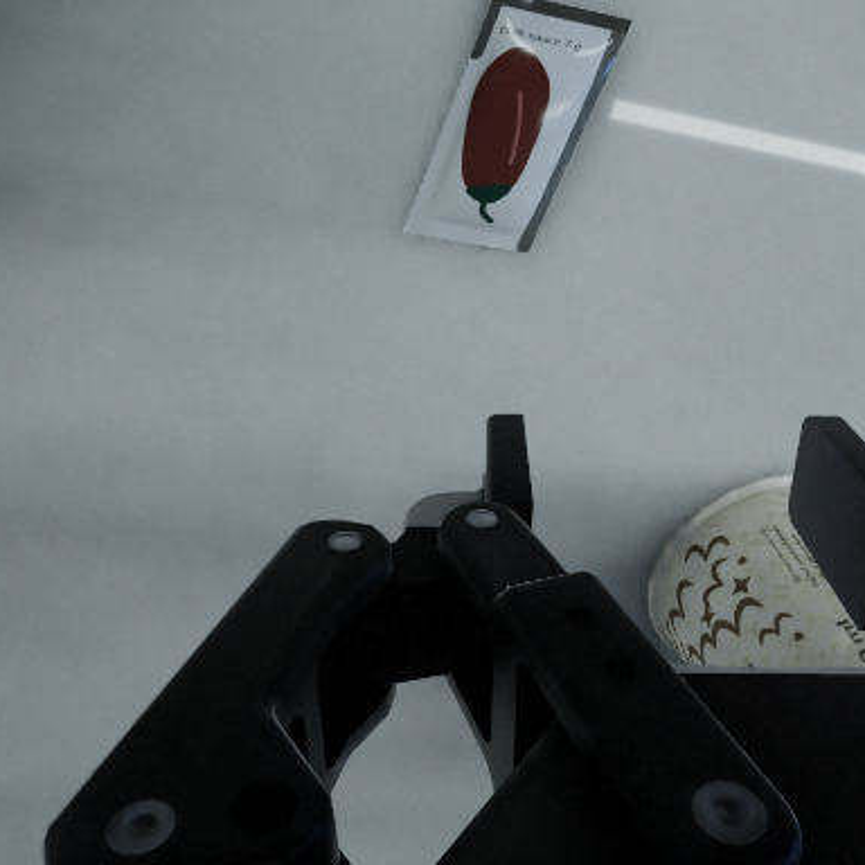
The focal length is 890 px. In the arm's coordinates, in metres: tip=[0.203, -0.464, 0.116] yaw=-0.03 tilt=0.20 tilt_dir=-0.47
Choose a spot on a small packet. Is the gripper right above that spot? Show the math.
Small packet: at (557, 61)
Spot straight below the gripper: (536, 280)
Offset right in the image ~ 0.002 m
Offset up in the image ~ 0.059 m
Image right, in the arm's axes = (cos(yaw), sin(yaw)) = (cos(-0.03), sin(-0.03)) = (1.000, -0.030)
Image up, in the arm's axes = (-sin(yaw), cos(yaw)) = (0.030, 1.000)
Move = offset right * image right + offset up * image up = 0.002 * (1.000, -0.030) + 0.059 * (0.030, 1.000) = (0.004, 0.059) m
Goal = tip + move = (0.203, -0.464) + (0.004, 0.059) = (0.207, -0.405) m
Distance to move = sqrt(0.004**2 + 0.059**2) = 0.059 m
Lined up (within 0.02 m)? 0.059 >= 0.02, so no
